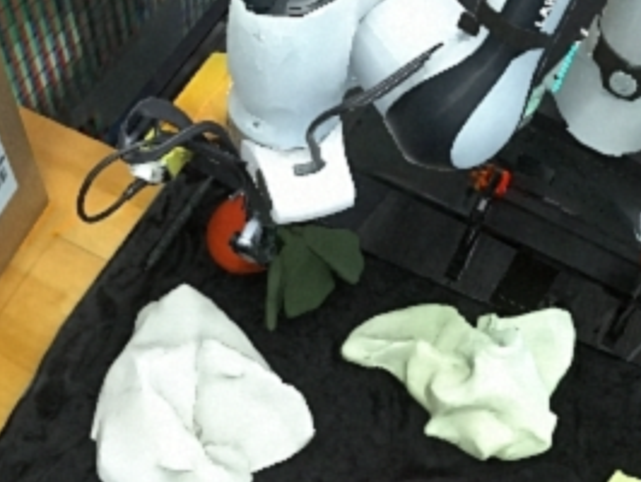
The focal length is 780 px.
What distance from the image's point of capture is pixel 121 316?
78.2 centimetres

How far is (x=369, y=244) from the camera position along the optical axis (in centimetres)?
191.9

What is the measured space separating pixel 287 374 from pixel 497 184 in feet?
1.149

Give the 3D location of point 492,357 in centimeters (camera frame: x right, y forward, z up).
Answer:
(15.7, 69.6, -10.8)

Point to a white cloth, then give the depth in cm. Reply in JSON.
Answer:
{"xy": [186, 384], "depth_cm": 69.3}

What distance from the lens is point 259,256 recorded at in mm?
686

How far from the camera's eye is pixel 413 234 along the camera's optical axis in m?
1.942

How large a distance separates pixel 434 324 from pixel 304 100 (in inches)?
13.64

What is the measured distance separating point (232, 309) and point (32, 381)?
0.716 ft

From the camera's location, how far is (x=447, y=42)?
0.491 metres

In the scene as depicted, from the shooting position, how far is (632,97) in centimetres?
85.4

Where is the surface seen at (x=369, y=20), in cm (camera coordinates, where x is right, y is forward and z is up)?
(3.5, 52.2, 15.2)

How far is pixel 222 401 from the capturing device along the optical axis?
733mm

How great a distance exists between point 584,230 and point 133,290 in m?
0.543

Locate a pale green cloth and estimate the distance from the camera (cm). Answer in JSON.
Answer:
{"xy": [432, 355], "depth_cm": 73.7}

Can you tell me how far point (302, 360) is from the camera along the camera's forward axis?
0.778 meters
